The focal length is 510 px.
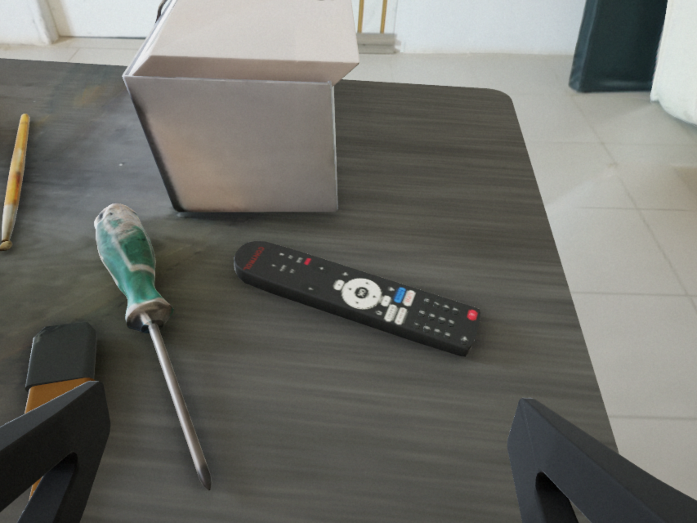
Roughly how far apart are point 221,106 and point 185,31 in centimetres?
6.4

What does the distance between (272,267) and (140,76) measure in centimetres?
15.4

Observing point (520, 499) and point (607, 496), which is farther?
point (520, 499)

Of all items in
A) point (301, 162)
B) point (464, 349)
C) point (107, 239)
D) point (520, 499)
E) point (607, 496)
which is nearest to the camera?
point (607, 496)

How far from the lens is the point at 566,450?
0.293 feet

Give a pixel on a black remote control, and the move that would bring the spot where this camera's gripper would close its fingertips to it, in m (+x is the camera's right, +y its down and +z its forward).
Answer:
(273, 275), offset (-0.045, -0.023, 0.249)

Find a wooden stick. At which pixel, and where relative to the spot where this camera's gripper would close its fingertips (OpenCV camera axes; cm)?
(16, 167), offset (-28.5, -11.7, 33.1)

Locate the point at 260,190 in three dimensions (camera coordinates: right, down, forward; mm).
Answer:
(-70, -56, 404)

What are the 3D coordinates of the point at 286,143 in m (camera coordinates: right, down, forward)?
(-0.046, -0.086, 0.374)

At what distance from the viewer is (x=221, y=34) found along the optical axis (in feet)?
1.18

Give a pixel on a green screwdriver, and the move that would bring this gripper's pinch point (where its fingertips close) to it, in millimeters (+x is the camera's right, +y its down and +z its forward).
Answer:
(127, 259), offset (-142, -34, 231)

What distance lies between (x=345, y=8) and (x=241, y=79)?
0.13 metres

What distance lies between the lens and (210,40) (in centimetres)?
35.1

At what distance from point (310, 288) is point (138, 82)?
7.03 inches

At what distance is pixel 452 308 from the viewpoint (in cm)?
35.0

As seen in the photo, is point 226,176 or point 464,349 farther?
point 226,176

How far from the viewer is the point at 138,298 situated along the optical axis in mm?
325

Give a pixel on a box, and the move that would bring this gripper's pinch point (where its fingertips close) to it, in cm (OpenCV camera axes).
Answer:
[292, 167], offset (-3.4, -10.4, 27.7)

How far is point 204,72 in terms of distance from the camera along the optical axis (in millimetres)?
335

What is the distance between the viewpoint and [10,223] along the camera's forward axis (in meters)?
0.40

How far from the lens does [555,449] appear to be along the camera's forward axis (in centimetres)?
9.3
